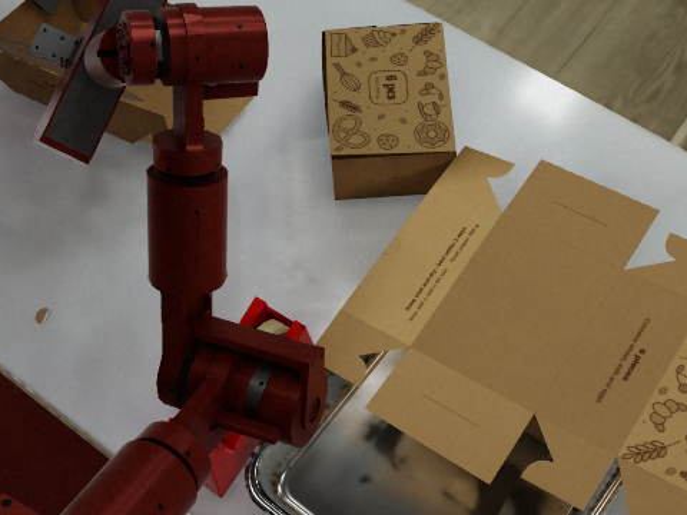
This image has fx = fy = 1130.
distance between the closed brown printed box at pixel x=405, y=67 and the surface at x=440, y=169 - 11.4 cm
est. distance the surface at x=601, y=362 to the surface at x=510, y=388 - 8.1 cm
camera depth of the closed brown printed box at pixel x=405, y=67 - 115.5 cm
